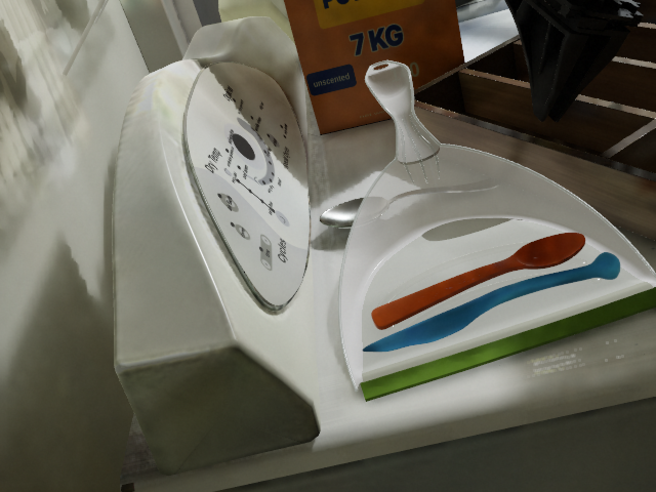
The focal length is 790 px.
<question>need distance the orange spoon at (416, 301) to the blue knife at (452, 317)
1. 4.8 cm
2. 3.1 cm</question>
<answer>2</answer>
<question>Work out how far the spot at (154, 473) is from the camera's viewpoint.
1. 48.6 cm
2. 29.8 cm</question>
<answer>1</answer>
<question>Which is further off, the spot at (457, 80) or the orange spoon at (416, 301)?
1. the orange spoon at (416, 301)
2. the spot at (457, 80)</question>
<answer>2</answer>
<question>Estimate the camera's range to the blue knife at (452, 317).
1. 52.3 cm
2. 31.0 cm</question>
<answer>1</answer>
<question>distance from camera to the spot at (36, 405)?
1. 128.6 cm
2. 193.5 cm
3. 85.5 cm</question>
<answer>3</answer>
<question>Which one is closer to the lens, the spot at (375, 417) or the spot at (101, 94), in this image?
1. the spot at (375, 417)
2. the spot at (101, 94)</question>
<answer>1</answer>
